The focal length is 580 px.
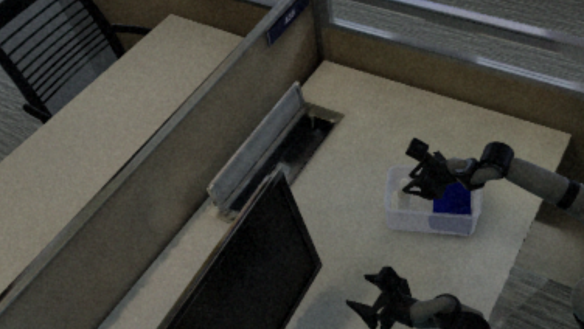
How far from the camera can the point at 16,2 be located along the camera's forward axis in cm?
209.1

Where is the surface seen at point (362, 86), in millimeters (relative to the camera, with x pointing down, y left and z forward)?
(-246, -225, 1867)

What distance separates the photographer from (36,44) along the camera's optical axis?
2.149 meters

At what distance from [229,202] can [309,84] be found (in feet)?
1.696

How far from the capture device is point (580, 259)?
1974mm

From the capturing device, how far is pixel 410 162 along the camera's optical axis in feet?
5.370

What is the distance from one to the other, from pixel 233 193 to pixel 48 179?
59.1cm

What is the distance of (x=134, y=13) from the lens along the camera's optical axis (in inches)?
95.85

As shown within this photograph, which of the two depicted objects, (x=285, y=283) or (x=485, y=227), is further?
(x=485, y=227)

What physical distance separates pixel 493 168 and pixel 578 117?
536mm

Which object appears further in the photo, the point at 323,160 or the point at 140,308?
the point at 323,160

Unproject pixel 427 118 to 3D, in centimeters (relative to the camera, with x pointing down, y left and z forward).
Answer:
(-13.4, -40.4, 173.8)

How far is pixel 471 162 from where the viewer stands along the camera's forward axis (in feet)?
4.088

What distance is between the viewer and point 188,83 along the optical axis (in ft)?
6.526

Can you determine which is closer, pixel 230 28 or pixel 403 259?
pixel 403 259

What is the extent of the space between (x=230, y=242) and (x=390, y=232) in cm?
58.7

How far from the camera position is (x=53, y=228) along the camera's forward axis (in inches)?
64.89
